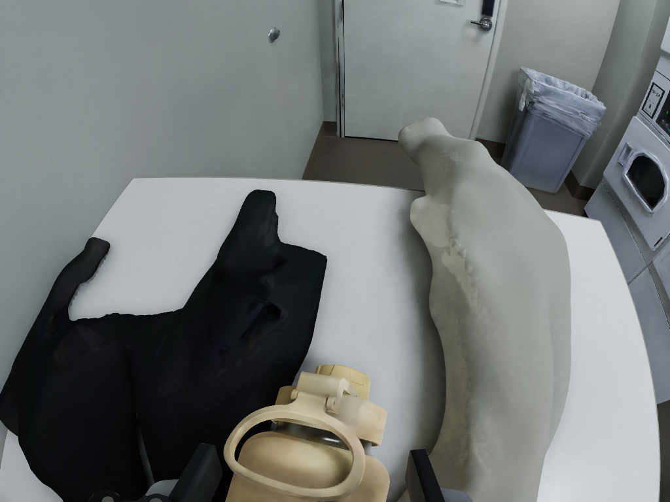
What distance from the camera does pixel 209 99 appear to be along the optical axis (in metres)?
0.61

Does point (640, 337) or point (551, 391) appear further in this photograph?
point (640, 337)

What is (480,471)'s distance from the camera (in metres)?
0.13

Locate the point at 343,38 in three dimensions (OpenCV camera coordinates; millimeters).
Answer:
(54, -1297, 1515)

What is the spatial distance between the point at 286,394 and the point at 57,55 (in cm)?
46.6

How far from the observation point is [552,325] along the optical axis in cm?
19.4

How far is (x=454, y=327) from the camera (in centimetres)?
20.9

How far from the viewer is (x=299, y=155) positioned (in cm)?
151.4

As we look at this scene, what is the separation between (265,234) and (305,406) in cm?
17.6

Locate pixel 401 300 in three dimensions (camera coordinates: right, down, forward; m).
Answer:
(0.062, 0.046, 0.275)

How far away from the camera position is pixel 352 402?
0.485ft

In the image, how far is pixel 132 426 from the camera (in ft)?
0.59

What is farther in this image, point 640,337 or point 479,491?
point 640,337

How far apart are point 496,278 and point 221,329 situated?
19.6 centimetres

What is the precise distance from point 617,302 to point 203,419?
44.6 centimetres

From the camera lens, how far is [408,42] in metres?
1.47

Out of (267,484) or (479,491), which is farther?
(479,491)
